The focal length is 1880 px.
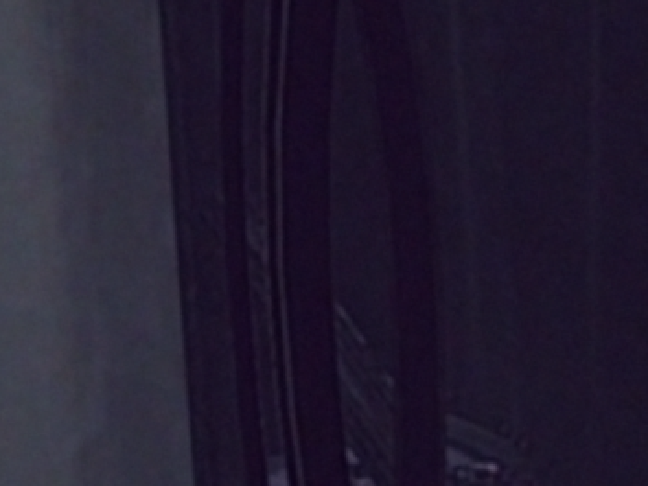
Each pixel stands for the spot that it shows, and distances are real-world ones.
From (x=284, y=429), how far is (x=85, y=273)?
61 mm

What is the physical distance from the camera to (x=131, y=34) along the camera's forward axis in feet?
1.382

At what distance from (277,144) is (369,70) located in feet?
0.093

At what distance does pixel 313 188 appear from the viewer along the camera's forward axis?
416 millimetres

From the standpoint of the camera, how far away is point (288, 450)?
43.8cm

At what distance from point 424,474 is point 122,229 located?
0.087m

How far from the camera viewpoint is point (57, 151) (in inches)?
16.26

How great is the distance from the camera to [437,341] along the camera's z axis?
414 mm

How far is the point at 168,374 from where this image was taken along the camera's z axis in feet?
1.431

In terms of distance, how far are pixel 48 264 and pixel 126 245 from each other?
0.018 meters

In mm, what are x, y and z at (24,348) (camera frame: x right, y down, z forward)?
(-69, 24, 430)

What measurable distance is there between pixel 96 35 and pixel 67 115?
1.9 centimetres

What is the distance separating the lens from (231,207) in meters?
0.450

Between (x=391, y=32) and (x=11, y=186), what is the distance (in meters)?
0.093

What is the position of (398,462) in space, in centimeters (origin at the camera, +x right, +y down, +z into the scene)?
(1.7, 4.9, 42.0)

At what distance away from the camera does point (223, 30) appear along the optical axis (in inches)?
17.34

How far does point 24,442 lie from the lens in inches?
17.20

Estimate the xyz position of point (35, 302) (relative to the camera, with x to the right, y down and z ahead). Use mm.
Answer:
(-65, 14, 424)
